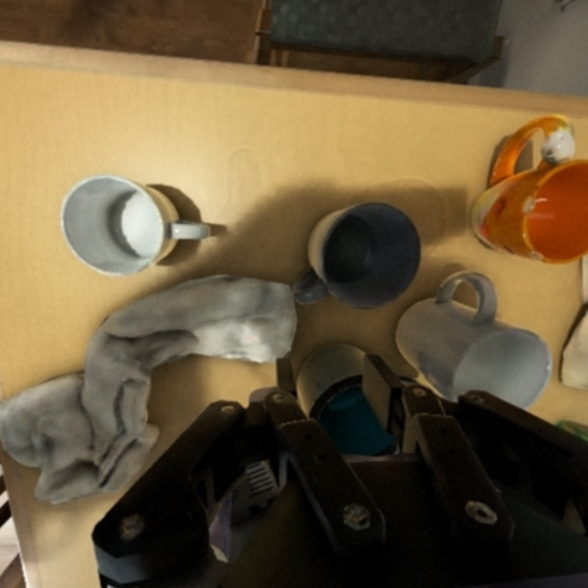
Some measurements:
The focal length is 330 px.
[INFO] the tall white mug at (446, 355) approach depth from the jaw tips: 105 mm
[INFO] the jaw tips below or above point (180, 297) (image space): below
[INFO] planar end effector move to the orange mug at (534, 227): 255 mm right, 68 mm up
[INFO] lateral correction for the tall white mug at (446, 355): right
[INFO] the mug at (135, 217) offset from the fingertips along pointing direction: 194 mm
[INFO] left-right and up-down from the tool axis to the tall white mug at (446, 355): 126 mm right, 38 mm down
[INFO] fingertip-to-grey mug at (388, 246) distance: 205 mm
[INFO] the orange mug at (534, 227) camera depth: 350 mm
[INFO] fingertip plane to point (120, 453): 150 mm
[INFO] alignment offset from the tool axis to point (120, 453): 184 mm left, 162 mm down
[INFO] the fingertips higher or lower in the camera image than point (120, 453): higher
